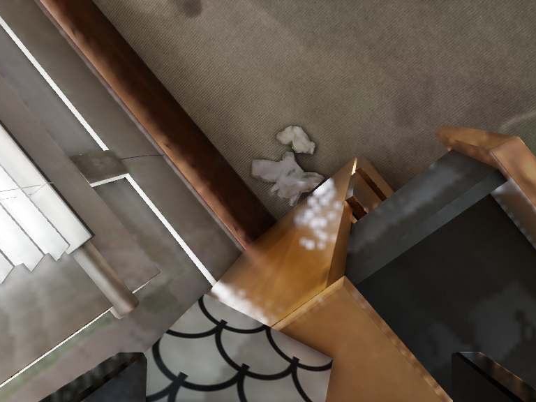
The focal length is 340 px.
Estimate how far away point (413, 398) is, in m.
0.240
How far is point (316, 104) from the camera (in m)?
0.975
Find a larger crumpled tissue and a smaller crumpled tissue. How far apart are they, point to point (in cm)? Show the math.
Larger crumpled tissue: at (278, 172), depth ≈ 102.7 cm
Smaller crumpled tissue: at (296, 137), depth ≈ 98.9 cm
Offset across the image ≈ 11.6 cm
Depth offset = 102.7 - 98.9 = 3.8 cm
Total distance = √(offset across the image² + depth offset²) = √(11.6² + 3.8²) = 12.2 cm
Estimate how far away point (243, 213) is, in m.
1.120
